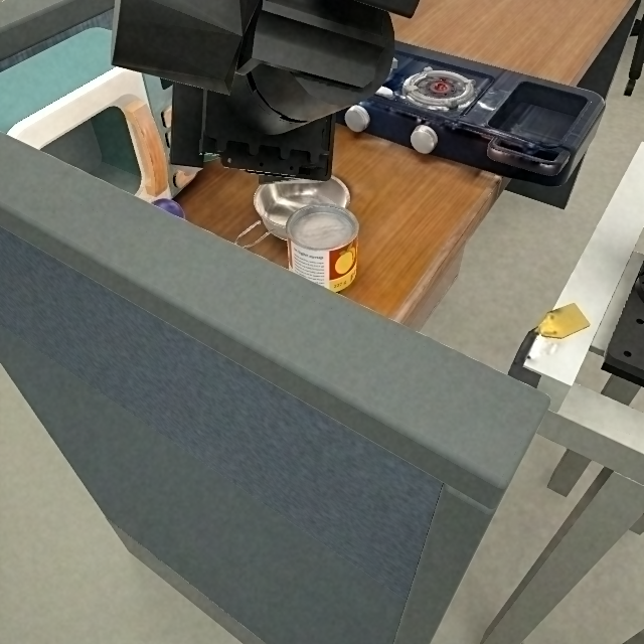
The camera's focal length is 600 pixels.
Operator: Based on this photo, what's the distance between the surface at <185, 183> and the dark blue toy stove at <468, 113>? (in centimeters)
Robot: 32.3 centimetres
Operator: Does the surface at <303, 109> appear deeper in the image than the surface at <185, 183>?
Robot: no
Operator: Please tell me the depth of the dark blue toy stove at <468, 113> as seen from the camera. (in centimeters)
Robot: 66.8 centimetres
